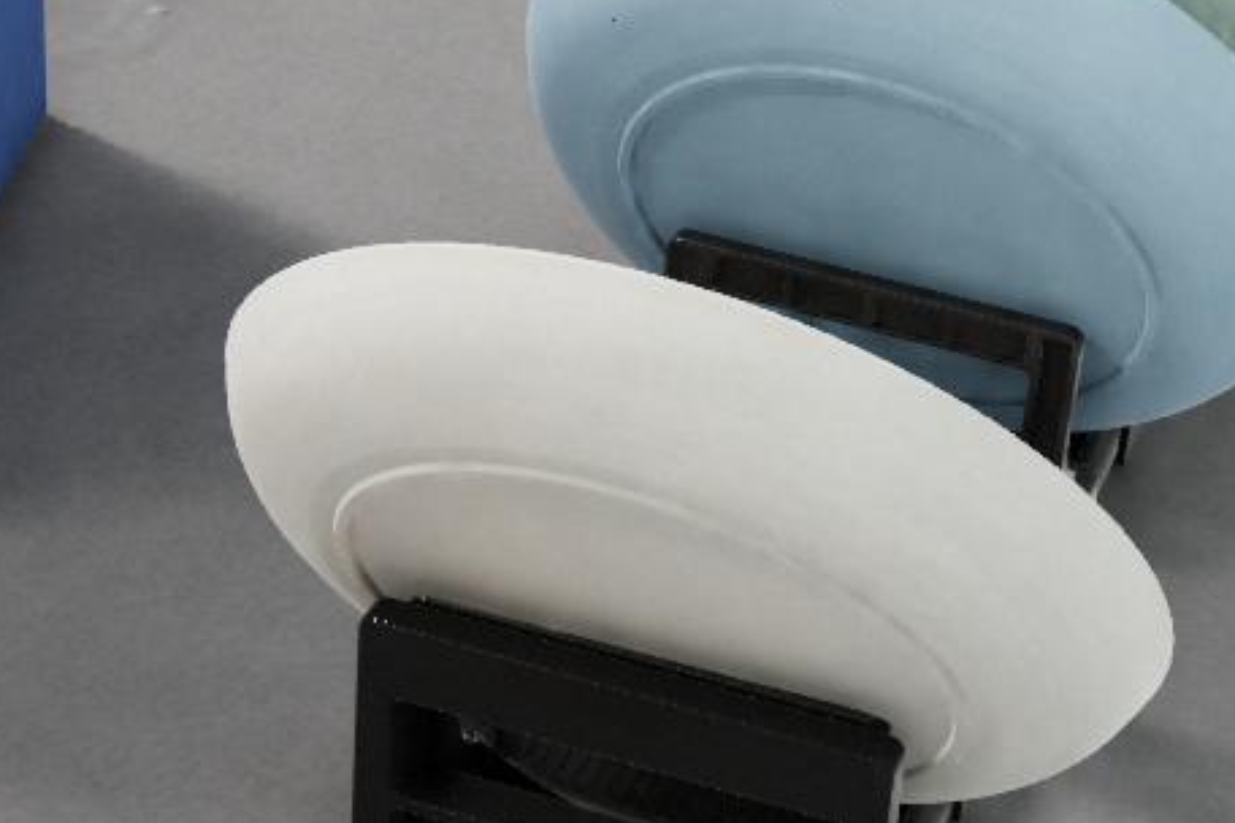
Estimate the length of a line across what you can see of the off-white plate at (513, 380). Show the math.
True size ≈ 18.9 cm
Opposite edges: (227, 342), (1166, 673)
Apparent size = √((1166 − 227)² + (673 − 342)²) = 996 px
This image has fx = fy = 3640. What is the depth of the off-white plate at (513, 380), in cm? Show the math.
Depth = focal length × true size / apparent size = 3640 × 18.9 / 996 = 69.1 cm
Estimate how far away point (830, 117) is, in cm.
80.2
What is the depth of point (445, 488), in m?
0.681
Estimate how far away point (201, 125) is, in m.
1.026
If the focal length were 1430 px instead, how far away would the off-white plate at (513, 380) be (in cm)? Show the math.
Depth = focal length × true size / apparent size = 1430 × 18.9 / 996 = 27.1 cm
